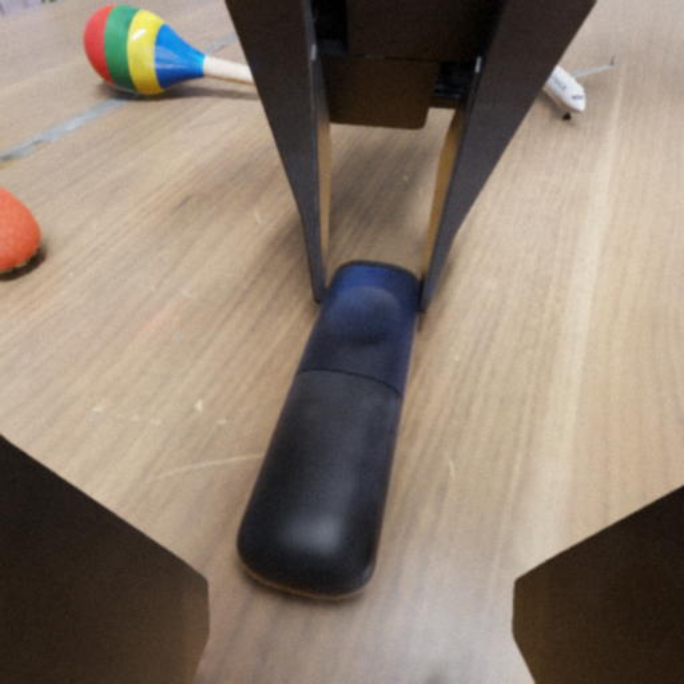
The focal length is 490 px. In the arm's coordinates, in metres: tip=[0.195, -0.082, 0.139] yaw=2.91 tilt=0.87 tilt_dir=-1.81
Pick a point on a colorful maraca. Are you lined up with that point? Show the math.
Colorful maraca: at (127, 63)
Spot straight below the gripper: (353, 657)
Offset right in the image ~ -0.156 m
Offset up in the image ~ 0.360 m
Image right, in the arm's axes = (cos(yaw), sin(yaw)) = (cos(2.91), sin(2.91)) = (-0.973, 0.230)
Image up, in the arm's axes = (-sin(yaw), cos(yaw)) = (-0.230, -0.973)
Move = offset right * image right + offset up * image up = -0.156 * (-0.973, 0.230) + 0.360 * (-0.230, -0.973) = (0.069, -0.386) m
New position = tip + move = (0.195, -0.082) + (0.069, -0.386) = (0.264, -0.468) m
Length of the move = sqrt(0.069**2 + (-0.386)**2) = 0.392 m
Lined up (within 0.02 m)? 0.392 >= 0.02, so no
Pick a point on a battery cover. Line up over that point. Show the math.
Battery cover: at (297, 547)
Spot straight below the gripper: (353, 657)
Offset right in the image ~ -0.015 m
Offset up in the image ~ 0.021 m
Image right, in the arm's axes = (cos(yaw), sin(yaw)) = (cos(2.91), sin(2.91)) = (-0.973, 0.230)
Image up, in the arm's axes = (-sin(yaw), cos(yaw)) = (-0.230, -0.973)
Move = offset right * image right + offset up * image up = -0.015 * (-0.973, 0.230) + 0.021 * (-0.230, -0.973) = (0.010, -0.024) m
New position = tip + move = (0.195, -0.082) + (0.010, -0.024) = (0.205, -0.106) m
Length of the move = sqrt(0.010**2 + (-0.024)**2) = 0.026 m
Lined up to begin with (within 0.02 m)? 0.026 >= 0.02, so no
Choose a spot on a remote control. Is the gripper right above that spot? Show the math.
Remote control: at (377, 315)
Spot straight below the gripper: (353, 657)
Offset right in the image ~ 0.011 m
Offset up in the image ~ 0.110 m
Image right, in the arm's axes = (cos(yaw), sin(yaw)) = (cos(2.91), sin(2.91)) = (-0.973, 0.230)
Image up, in the arm's axes = (-sin(yaw), cos(yaw)) = (-0.230, -0.973)
Move = offset right * image right + offset up * image up = 0.011 * (-0.973, 0.230) + 0.110 * (-0.230, -0.973) = (-0.036, -0.104) m
New position = tip + move = (0.195, -0.082) + (-0.036, -0.104) = (0.159, -0.186) m
Length of the move = sqrt((-0.036)**2 + (-0.104)**2) = 0.110 m
Lined up (within 0.02 m)? 0.110 >= 0.02, so no
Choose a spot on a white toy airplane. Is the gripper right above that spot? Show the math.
White toy airplane: at (563, 82)
Spot straight below the gripper: (353, 657)
Offset right in the image ~ 0.159 m
Offset up in the image ~ 0.352 m
Image right, in the arm's axes = (cos(yaw), sin(yaw)) = (cos(2.91), sin(2.91)) = (-0.973, 0.230)
Image up, in the arm's axes = (-sin(yaw), cos(yaw)) = (-0.230, -0.973)
Move = offset right * image right + offset up * image up = 0.159 * (-0.973, 0.230) + 0.352 * (-0.230, -0.973) = (-0.236, -0.306) m
New position = tip + move = (0.195, -0.082) + (-0.236, -0.306) = (-0.041, -0.388) m
Length of the move = sqrt((-0.236)**2 + (-0.306)**2) = 0.386 m
Lined up (within 0.02 m)? 0.386 >= 0.02, so no
